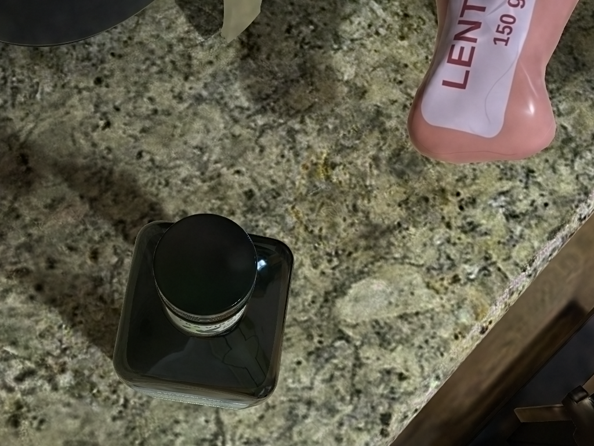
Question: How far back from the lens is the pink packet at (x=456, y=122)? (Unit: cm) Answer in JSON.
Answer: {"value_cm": 37.7}

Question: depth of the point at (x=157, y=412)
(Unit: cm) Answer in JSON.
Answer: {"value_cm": 51.8}

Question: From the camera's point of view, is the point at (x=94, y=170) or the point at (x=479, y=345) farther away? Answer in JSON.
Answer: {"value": "point at (x=479, y=345)"}

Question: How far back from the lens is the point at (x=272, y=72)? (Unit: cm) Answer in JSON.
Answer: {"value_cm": 58.5}

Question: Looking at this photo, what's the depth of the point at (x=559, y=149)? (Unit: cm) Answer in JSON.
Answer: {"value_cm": 59.6}

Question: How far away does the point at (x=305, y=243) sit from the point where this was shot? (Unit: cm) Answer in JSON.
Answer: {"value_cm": 55.7}

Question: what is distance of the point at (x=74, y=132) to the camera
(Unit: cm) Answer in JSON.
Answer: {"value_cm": 55.7}

